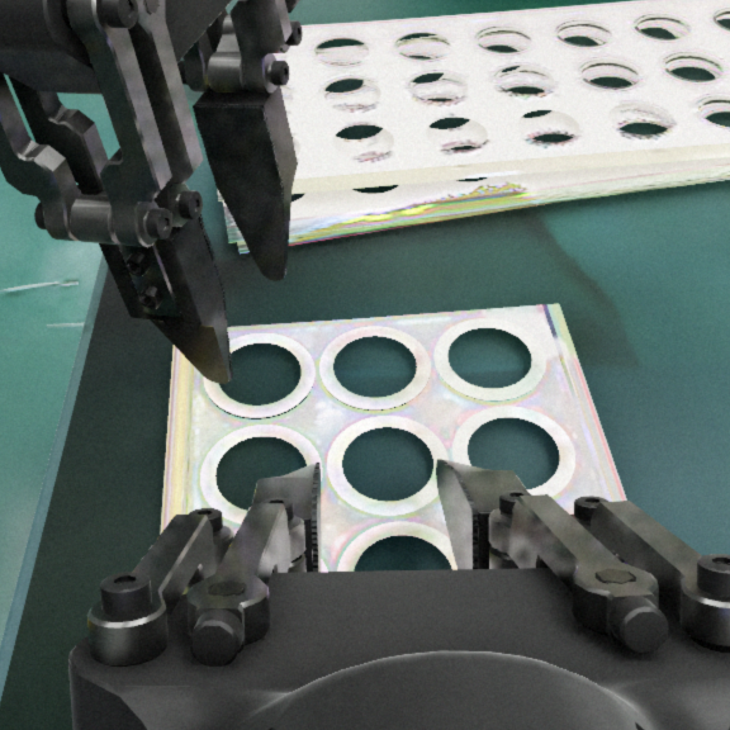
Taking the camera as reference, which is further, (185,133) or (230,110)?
(230,110)

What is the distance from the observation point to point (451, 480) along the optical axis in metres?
0.205

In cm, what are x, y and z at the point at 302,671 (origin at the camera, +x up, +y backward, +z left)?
(-3.8, -11.4, 0.8)

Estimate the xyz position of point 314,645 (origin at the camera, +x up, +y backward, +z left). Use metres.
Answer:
(-0.036, -0.121, 0.007)

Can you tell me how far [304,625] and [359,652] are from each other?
1.1 cm

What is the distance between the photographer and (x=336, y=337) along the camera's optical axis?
0.931 feet

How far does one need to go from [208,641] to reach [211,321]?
118 mm

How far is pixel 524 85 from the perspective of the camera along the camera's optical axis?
1.244 ft

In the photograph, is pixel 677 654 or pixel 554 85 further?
pixel 554 85

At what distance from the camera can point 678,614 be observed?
0.130 metres

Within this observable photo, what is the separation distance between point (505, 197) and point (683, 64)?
0.124m

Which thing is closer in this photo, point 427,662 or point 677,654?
point 427,662

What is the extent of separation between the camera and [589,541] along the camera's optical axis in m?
0.138

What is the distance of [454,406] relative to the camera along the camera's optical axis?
0.265 meters

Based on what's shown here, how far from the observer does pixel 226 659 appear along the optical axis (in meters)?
0.115

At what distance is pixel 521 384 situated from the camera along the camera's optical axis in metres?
0.270

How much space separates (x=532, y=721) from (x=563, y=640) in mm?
42
